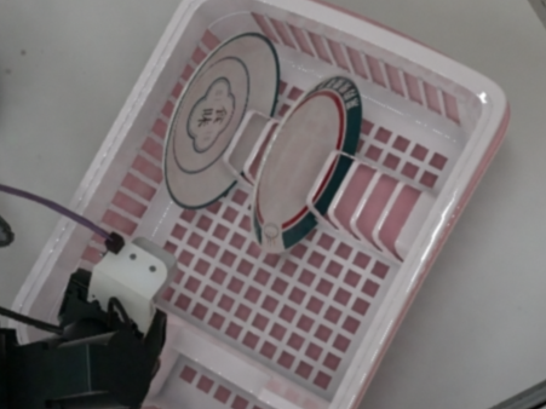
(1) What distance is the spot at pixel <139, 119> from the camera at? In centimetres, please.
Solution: 106.6
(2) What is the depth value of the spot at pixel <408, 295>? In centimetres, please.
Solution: 97.1
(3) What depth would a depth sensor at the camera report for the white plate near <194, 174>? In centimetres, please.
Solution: 110.9
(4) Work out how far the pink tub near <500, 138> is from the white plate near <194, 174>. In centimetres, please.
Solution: 29.6
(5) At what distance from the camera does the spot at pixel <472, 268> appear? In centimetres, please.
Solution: 111.2
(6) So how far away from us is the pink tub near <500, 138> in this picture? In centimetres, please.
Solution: 98.3
